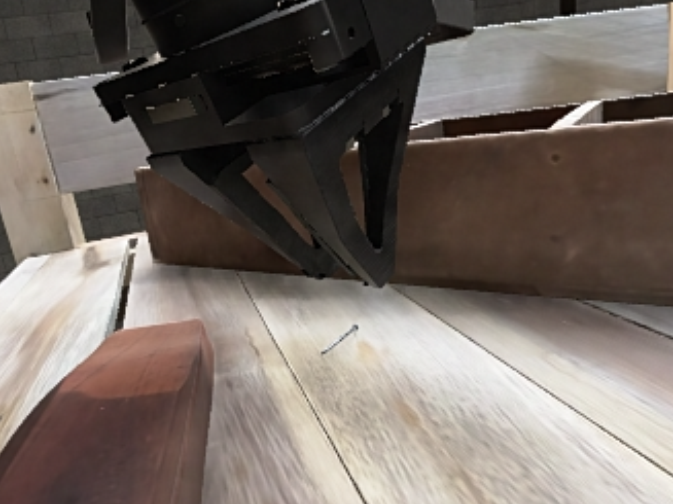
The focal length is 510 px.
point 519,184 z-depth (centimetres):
23.0
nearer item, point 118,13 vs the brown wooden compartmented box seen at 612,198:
point 118,13
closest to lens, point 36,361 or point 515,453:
point 515,453
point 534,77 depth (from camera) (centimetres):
58.4
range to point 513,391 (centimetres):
17.0
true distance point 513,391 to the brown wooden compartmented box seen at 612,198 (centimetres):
9.6
